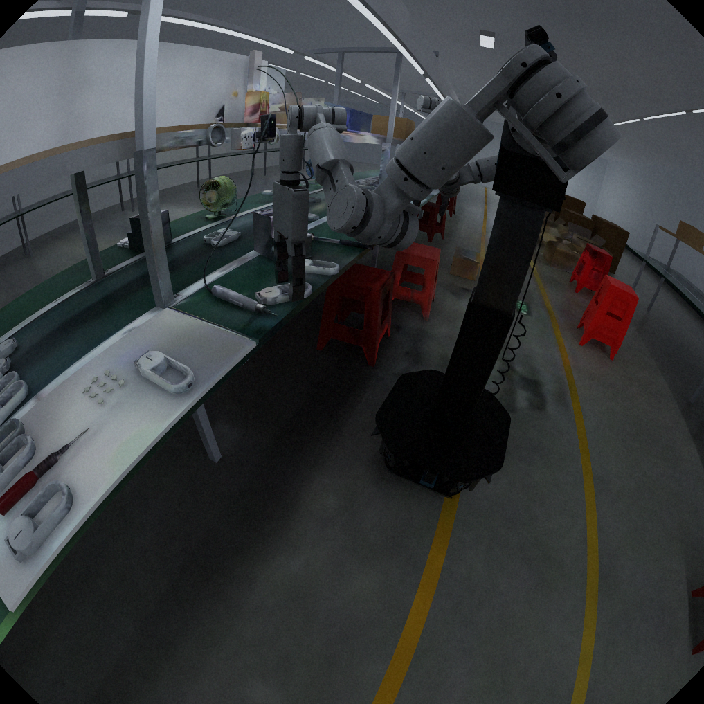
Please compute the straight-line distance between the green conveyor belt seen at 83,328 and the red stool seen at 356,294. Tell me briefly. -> Close to 126.2 centimeters.
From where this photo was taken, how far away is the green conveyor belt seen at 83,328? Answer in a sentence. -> Its depth is about 68.6 centimeters.
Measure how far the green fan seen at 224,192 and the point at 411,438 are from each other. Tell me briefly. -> About 142.0 centimeters apart.
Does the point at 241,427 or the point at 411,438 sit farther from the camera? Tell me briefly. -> The point at 241,427, I'd say.
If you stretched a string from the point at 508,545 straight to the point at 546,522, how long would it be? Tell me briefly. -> About 23.4 centimeters, straight-line.
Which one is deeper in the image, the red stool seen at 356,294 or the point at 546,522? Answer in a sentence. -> It's the red stool seen at 356,294.
